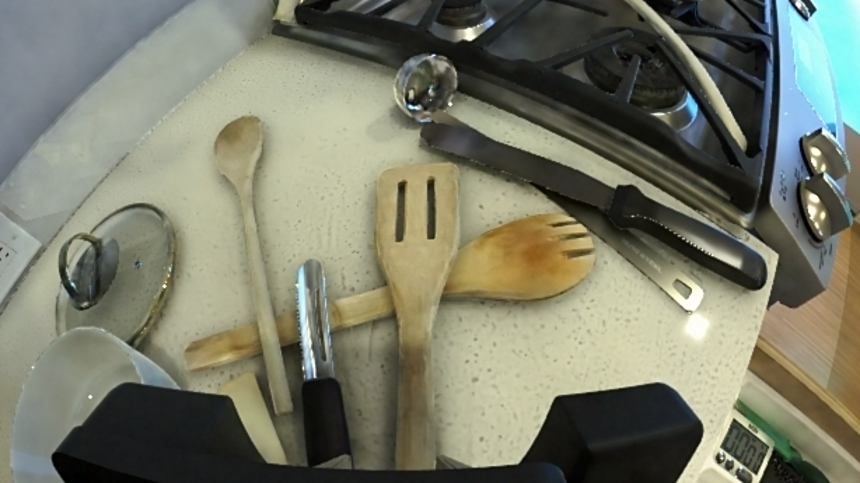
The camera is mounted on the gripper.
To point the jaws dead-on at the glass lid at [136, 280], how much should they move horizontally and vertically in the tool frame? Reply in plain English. 8.5 inches left and 0.2 inches up in the end effector's frame.
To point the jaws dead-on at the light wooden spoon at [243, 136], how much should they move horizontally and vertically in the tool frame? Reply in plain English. 5.9 inches left and 4.3 inches up in the end effector's frame.
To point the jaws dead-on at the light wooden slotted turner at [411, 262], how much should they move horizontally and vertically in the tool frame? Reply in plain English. 0.4 inches right and 1.5 inches up in the end effector's frame.
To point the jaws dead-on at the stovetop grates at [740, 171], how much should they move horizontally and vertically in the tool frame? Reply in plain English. 9.5 inches right and 4.4 inches up in the end effector's frame.
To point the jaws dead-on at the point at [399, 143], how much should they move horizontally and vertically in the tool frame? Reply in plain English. 0.1 inches right and 4.0 inches up in the end effector's frame.
